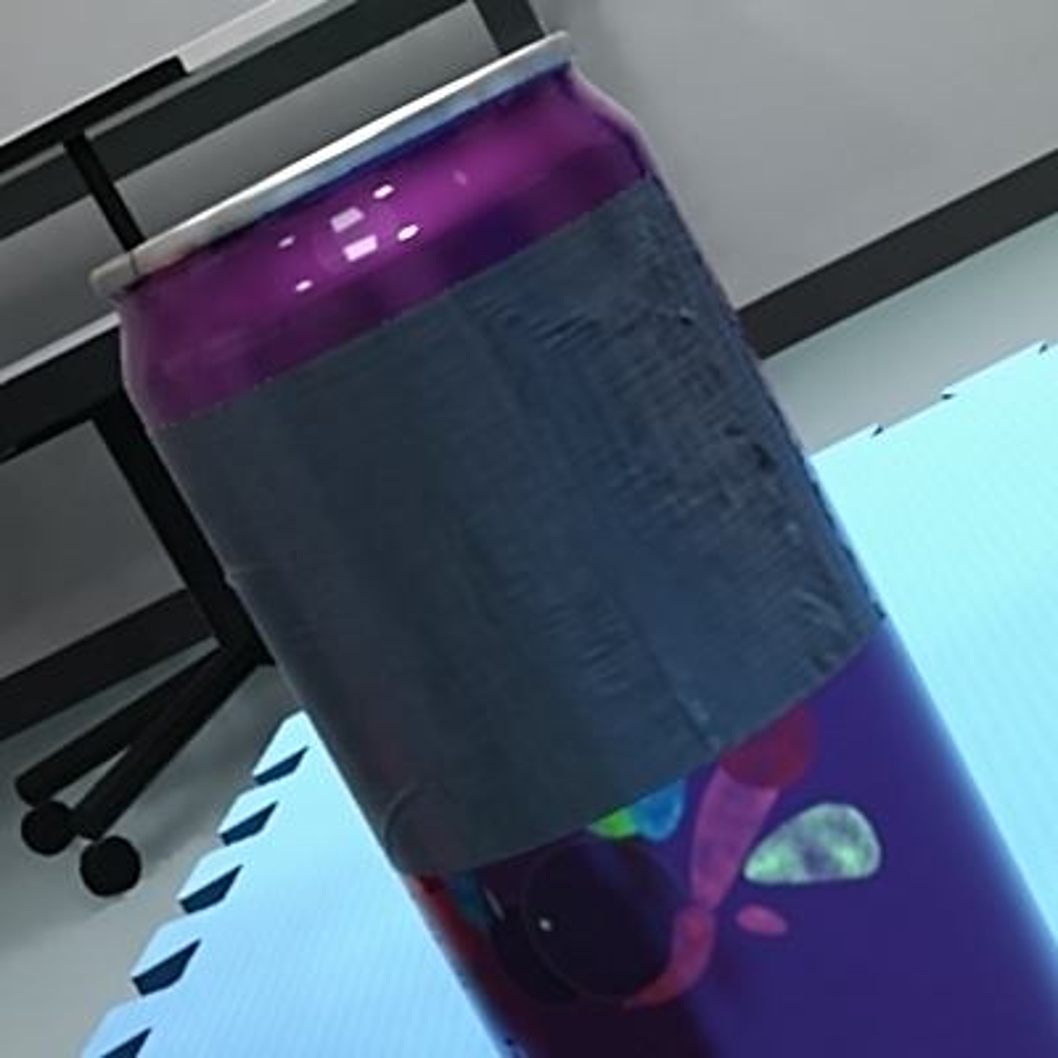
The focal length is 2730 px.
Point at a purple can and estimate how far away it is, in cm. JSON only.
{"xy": [517, 392], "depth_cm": 25.2}
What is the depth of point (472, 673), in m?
0.256
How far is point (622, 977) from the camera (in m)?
0.263
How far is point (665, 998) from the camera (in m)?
0.263
